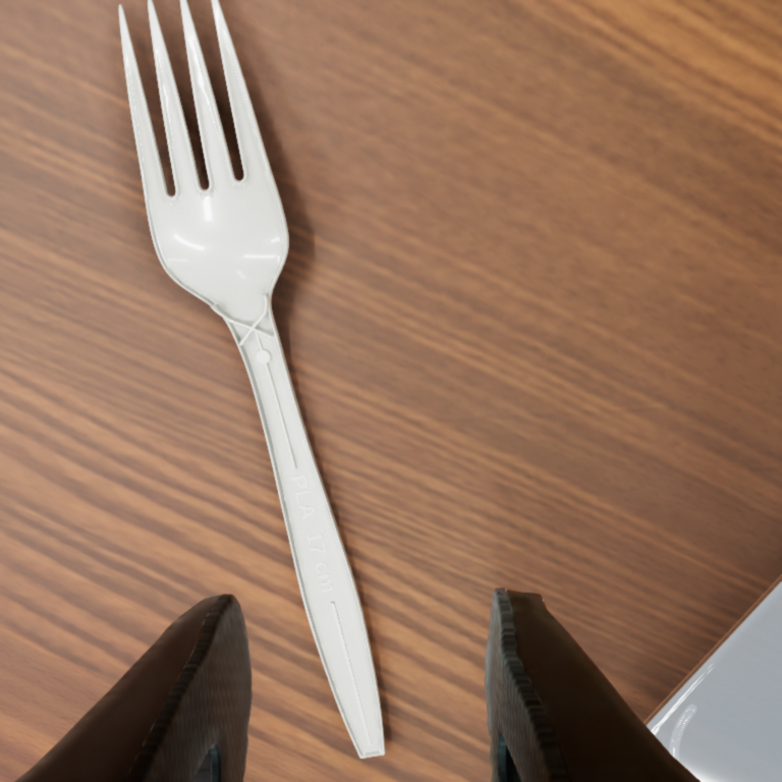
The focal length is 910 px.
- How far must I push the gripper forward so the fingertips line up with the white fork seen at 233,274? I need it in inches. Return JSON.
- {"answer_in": 3.9}
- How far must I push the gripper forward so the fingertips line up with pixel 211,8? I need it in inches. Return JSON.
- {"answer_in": 4.8}
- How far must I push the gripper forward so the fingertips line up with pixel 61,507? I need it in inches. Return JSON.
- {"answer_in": 4.0}
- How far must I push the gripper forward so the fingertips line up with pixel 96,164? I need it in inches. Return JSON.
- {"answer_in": 4.6}
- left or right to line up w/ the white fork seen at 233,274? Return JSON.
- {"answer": "left"}
